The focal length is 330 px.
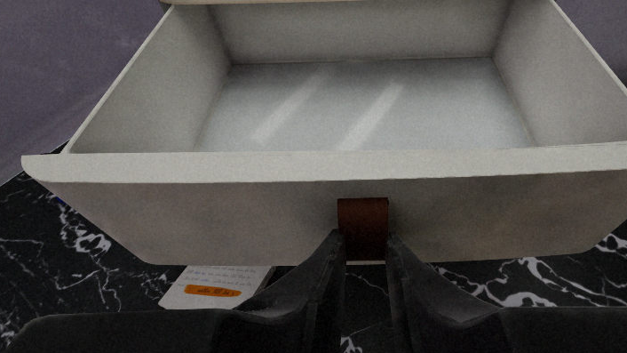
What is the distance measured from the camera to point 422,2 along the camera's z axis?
0.779 ft

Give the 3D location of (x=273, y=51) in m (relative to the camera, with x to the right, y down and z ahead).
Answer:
(-0.031, -0.105, 0.283)

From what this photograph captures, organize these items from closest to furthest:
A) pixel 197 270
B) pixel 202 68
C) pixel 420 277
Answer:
pixel 420 277
pixel 202 68
pixel 197 270

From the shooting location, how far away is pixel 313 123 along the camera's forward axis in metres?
0.24

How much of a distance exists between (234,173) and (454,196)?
0.275ft

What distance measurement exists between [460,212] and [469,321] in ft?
0.32

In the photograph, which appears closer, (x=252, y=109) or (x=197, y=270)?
(x=252, y=109)

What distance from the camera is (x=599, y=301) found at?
27.3 cm

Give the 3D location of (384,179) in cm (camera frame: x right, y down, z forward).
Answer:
(2.7, 0.1, 11.6)

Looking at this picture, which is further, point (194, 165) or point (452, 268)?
point (452, 268)

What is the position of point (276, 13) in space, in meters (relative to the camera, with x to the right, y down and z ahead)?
(-0.026, -0.126, 0.260)

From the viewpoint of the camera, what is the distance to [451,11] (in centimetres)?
23.9

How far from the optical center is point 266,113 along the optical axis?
251mm

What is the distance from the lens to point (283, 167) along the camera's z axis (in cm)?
12.6

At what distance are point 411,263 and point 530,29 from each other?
201 millimetres

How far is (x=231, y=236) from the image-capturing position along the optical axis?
160mm

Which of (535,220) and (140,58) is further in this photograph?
(140,58)

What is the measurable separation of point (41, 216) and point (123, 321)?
1.638 feet

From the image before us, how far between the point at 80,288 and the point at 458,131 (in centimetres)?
39.2

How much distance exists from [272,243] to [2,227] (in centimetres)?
43.1

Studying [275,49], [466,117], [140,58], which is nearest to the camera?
[140,58]

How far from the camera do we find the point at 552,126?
0.18 meters

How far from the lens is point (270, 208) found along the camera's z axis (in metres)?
0.14
